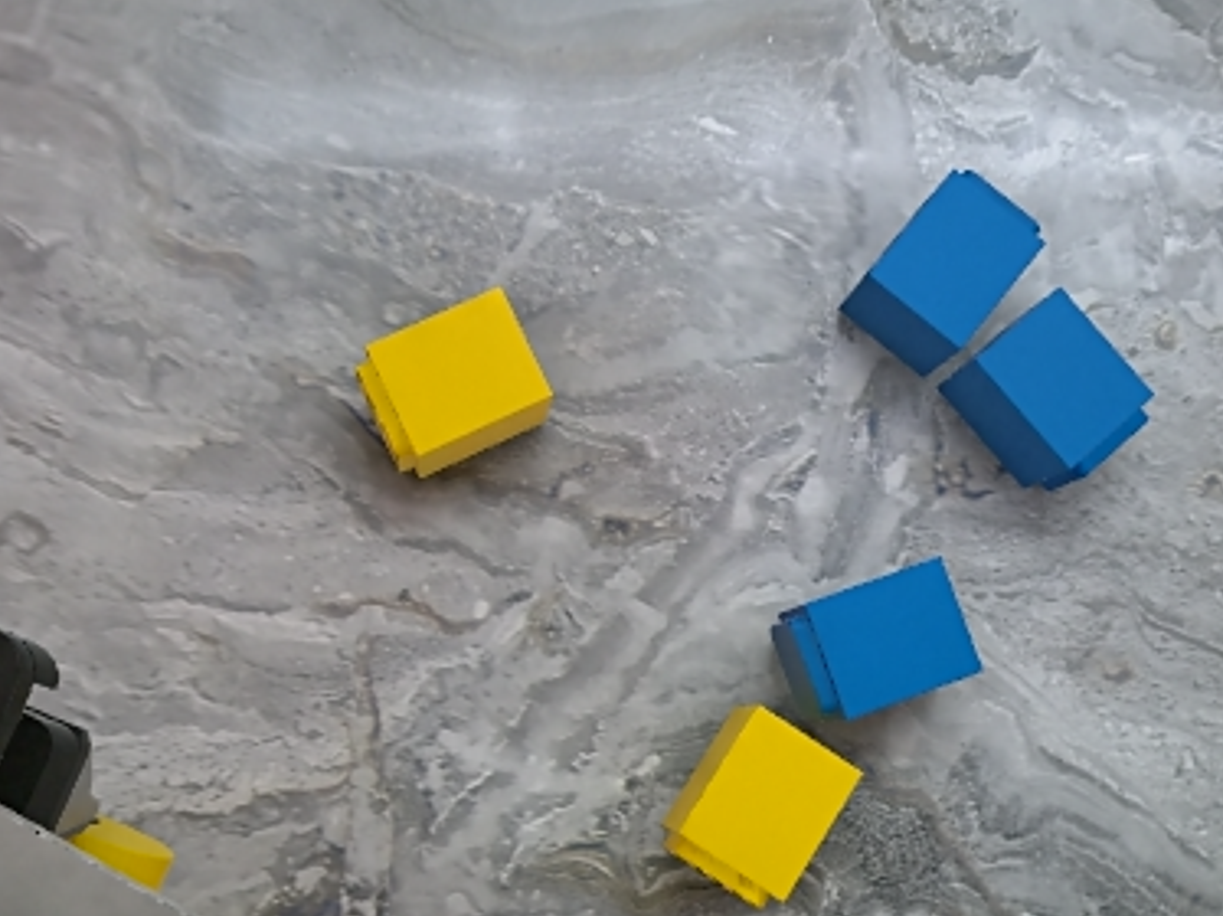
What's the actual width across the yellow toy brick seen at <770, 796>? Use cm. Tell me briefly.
Something like 4.0cm.
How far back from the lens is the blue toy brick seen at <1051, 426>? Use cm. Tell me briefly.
Its depth is about 38.4cm.
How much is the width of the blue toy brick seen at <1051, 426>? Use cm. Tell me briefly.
That'd be about 4.3cm.
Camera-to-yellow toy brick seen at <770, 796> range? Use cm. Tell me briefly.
About 36.8cm.
